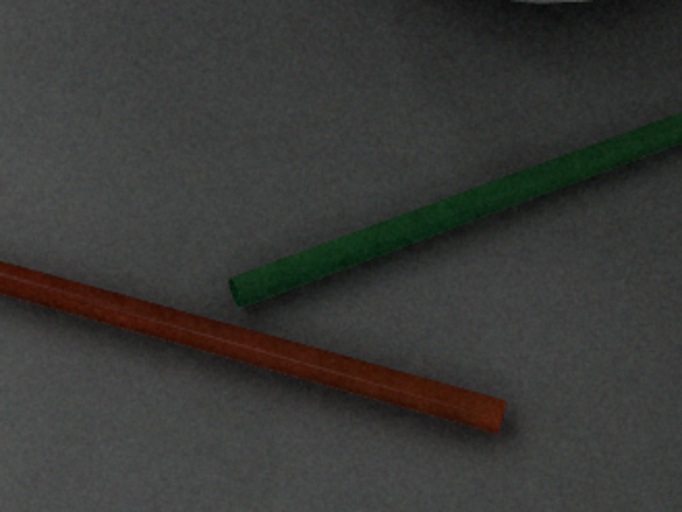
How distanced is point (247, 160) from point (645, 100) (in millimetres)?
114

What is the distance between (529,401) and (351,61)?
122mm

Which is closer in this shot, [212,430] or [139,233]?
[212,430]

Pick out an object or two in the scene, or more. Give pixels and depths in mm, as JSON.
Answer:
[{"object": "green straw", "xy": [351, 253], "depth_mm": 335}, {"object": "orange straw", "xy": [440, 407], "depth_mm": 309}]

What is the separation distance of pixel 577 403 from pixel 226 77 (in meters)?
0.138

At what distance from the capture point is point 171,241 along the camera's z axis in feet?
1.129

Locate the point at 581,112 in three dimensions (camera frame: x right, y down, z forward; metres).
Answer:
(0.067, -0.040, 0.378)

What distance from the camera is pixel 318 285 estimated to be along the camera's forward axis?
337 mm

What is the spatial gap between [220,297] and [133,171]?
4.9cm

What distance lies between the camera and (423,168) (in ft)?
1.190

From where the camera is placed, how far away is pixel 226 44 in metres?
0.390

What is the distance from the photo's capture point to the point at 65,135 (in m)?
0.366

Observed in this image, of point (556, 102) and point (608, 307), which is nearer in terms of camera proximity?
point (608, 307)

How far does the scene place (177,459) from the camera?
0.305 m

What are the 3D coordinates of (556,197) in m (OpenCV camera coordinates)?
(0.057, -0.015, 0.358)

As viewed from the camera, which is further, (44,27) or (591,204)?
(44,27)

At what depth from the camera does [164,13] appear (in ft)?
1.305

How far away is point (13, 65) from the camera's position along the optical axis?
1.253 ft
